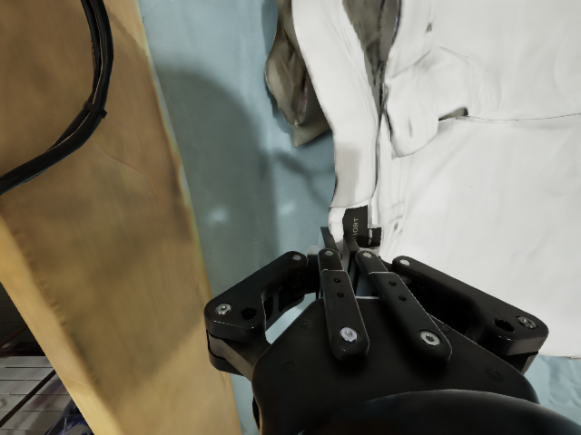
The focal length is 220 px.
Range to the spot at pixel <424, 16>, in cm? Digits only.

13.9

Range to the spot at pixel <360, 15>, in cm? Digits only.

15.7

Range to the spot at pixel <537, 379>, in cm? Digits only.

34.9

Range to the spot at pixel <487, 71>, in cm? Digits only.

20.3

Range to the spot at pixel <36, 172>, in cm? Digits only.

8.6

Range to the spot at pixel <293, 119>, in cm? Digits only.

18.9

